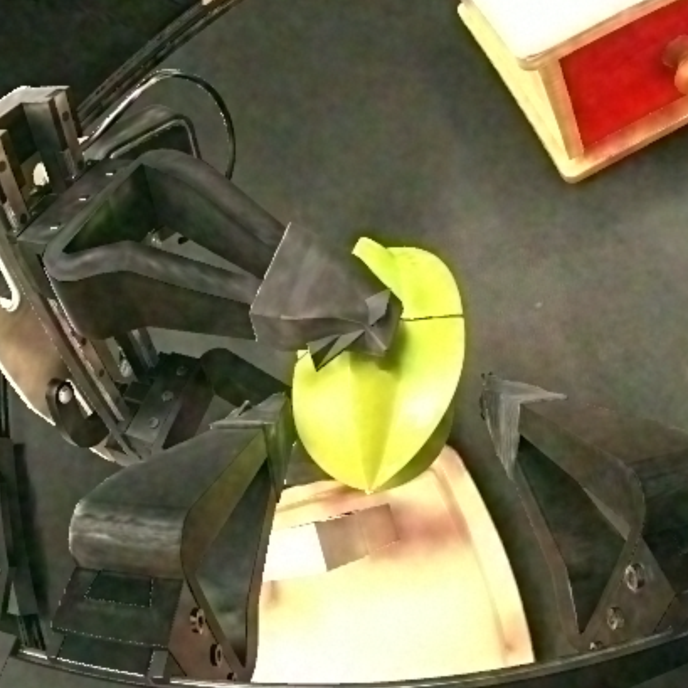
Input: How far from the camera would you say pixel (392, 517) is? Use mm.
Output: 261 mm
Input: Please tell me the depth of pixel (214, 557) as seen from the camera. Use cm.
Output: 10.7 cm
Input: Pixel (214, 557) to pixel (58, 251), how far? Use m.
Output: 0.075 m
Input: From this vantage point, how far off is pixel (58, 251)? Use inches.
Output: 4.0 in
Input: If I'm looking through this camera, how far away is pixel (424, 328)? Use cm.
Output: 12.9 cm
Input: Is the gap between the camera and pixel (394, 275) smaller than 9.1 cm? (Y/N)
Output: N
